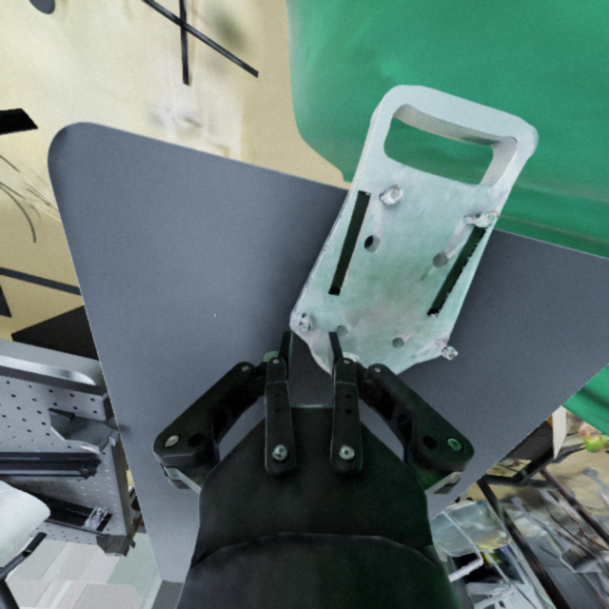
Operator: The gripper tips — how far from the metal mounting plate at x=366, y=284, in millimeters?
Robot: 84 millimeters, roughly.
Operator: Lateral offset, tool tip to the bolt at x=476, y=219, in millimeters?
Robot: 135 millimeters right or so.
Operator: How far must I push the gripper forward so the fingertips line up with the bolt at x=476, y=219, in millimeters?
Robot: Close to 26 millimeters.
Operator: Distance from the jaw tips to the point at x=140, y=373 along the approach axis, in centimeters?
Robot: About 7.1 centimeters.
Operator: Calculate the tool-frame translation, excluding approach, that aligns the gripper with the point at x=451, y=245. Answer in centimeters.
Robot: You'd move 13.4 centimeters right and 7.6 centimeters up.
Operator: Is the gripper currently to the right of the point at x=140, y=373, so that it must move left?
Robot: Yes.
